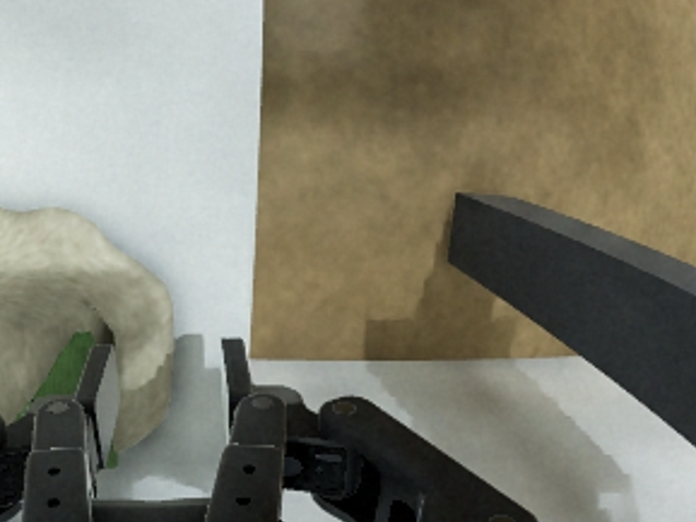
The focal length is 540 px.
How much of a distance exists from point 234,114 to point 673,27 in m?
1.281

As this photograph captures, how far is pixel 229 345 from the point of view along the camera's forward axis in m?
0.154

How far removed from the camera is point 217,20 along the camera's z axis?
0.536 ft

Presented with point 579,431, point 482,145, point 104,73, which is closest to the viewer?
point 104,73

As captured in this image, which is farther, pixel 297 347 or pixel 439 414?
pixel 297 347

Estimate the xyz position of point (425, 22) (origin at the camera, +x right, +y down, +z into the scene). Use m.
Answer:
(0.151, -0.409, 0.885)

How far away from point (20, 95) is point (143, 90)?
4.3 cm

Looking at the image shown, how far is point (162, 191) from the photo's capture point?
174 millimetres

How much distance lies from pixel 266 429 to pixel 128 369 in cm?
8.4

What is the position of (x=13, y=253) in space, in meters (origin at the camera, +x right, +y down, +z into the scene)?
(-0.108, -0.003, 0.152)

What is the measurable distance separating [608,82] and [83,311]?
1.140 metres

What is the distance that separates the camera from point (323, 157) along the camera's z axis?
90.1 cm

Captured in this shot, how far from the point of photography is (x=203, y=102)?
16.9 centimetres

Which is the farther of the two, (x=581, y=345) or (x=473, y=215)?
(x=473, y=215)

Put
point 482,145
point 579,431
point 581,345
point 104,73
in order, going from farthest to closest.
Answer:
point 482,145 > point 579,431 > point 581,345 > point 104,73

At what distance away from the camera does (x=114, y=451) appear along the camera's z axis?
0.175 m

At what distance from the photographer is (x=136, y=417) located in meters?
0.177

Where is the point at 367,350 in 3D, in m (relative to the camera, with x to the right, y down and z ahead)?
(0.039, 0.168, 1.026)

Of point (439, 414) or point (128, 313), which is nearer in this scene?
point (128, 313)

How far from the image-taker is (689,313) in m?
0.472

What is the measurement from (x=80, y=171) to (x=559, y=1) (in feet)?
3.458

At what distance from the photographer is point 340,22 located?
2.776ft

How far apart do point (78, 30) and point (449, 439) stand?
77.6cm
